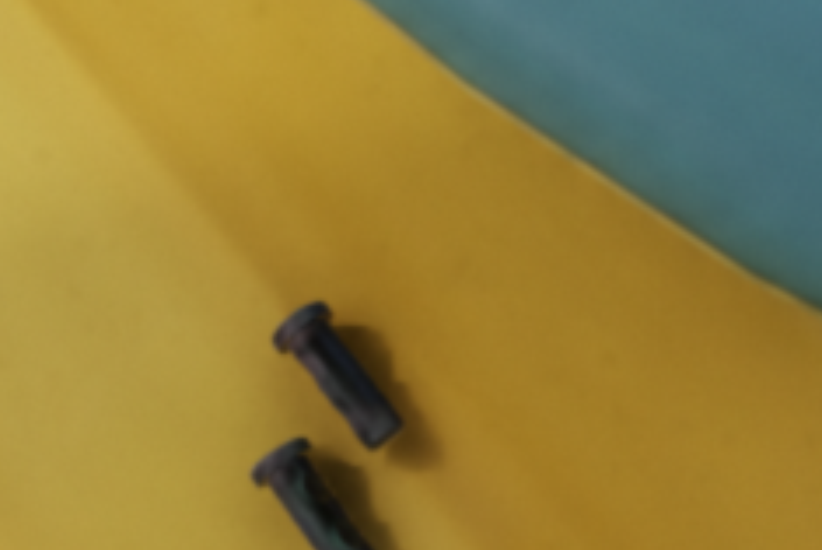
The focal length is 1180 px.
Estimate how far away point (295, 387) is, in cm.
13.2
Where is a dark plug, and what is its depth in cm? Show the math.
Position in the image: (355, 404)
Edges: (291, 315), (398, 434)
Size in the image = √((398 - 291)² + (434 - 315)²) = 160 px
Real size ≈ 1.7 cm
Distance from the camera = focal length × real size / size in the image = 1180 × 1.7 / 160 = 12.5 cm
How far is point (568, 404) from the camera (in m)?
0.132
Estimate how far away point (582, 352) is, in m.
0.133
